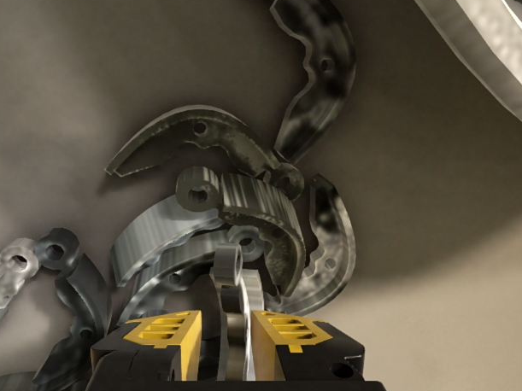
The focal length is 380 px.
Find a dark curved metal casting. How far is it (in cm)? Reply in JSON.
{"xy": [70, 366], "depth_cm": 18.5}
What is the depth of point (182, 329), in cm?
13.0
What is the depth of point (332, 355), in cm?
10.6
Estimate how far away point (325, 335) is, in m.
0.122
